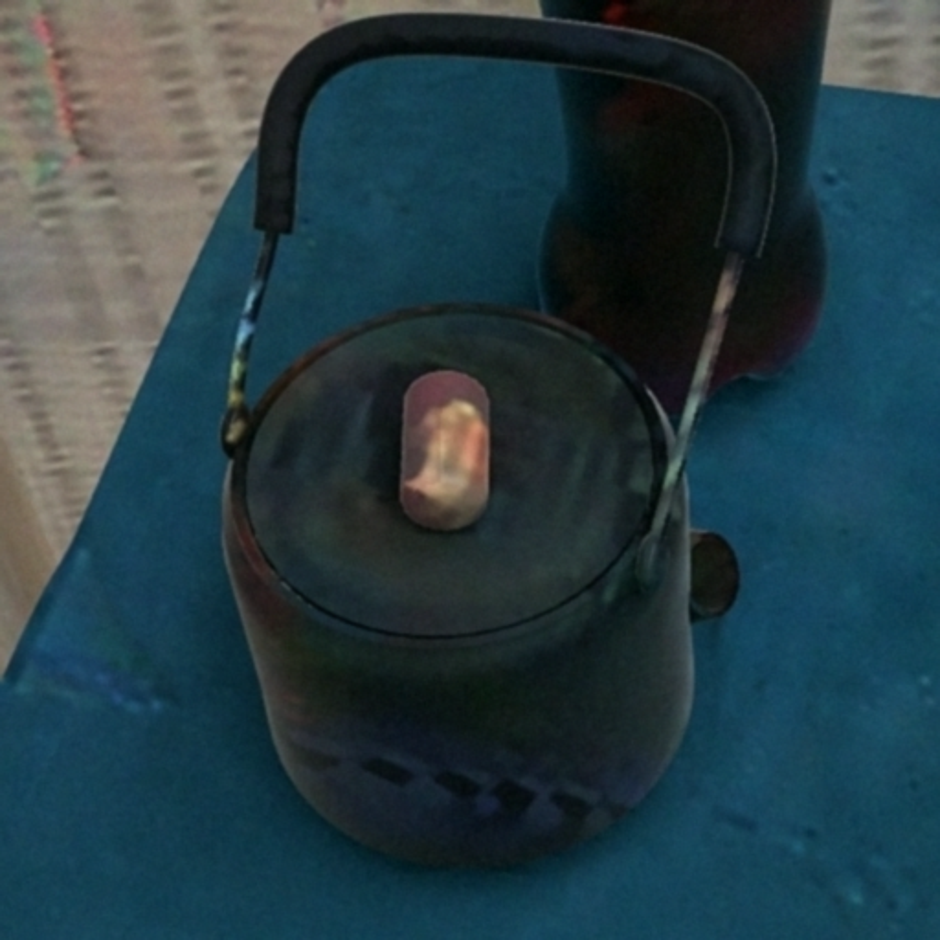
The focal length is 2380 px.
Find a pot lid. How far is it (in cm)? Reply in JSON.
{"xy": [461, 518], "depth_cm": 36.6}
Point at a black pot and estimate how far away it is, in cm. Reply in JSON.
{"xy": [463, 738], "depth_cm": 37.7}
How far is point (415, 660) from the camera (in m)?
0.365
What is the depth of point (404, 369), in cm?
39.3
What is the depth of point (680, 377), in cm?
45.7
